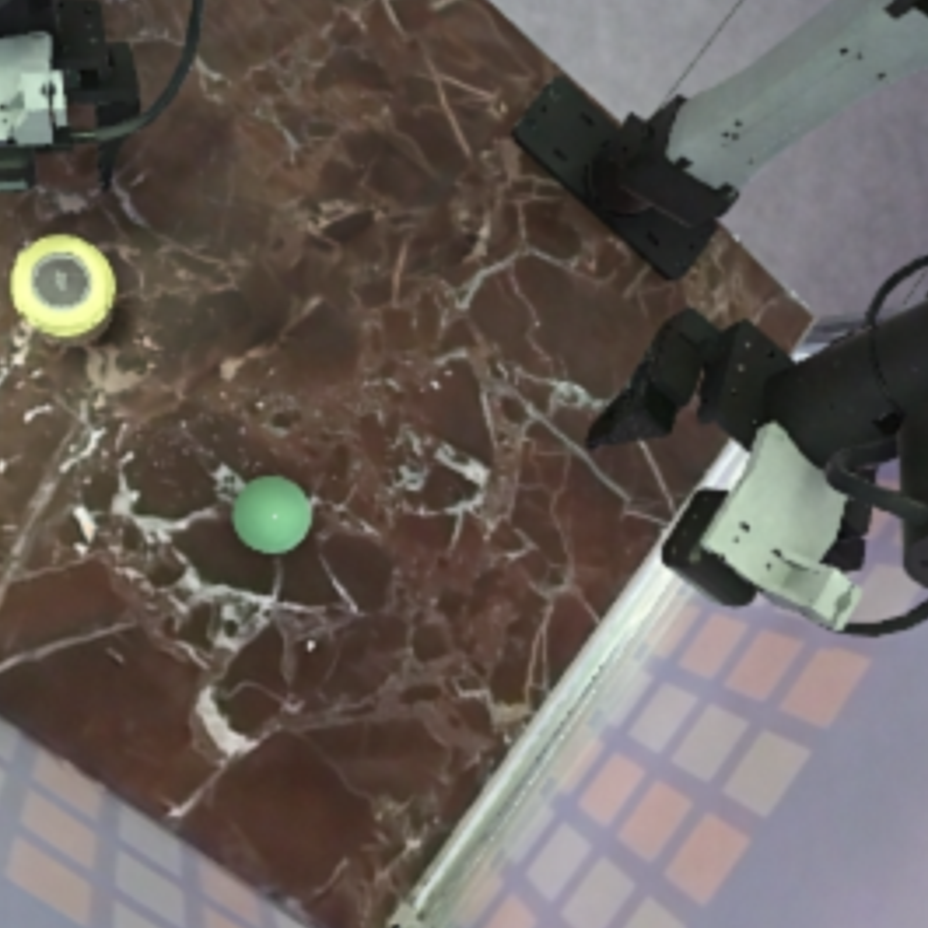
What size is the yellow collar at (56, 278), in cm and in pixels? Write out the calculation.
True span ≈ 6.2 cm
Edges: (26, 248), (99, 321)
Span in the image = √((99 - 26)² + (321 - 248)²) = 103 px
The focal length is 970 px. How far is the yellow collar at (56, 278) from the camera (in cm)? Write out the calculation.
Depth = focal length · true span / span in the image = 970 · 6.2 / 103 = 58.4 cm
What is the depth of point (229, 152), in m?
0.770
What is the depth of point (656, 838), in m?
0.752
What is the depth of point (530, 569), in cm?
83.6
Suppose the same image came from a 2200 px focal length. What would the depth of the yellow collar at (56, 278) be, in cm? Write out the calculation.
Depth = focal length · true span / span in the image = 2200 · 6.2 / 103 = 132.4 cm
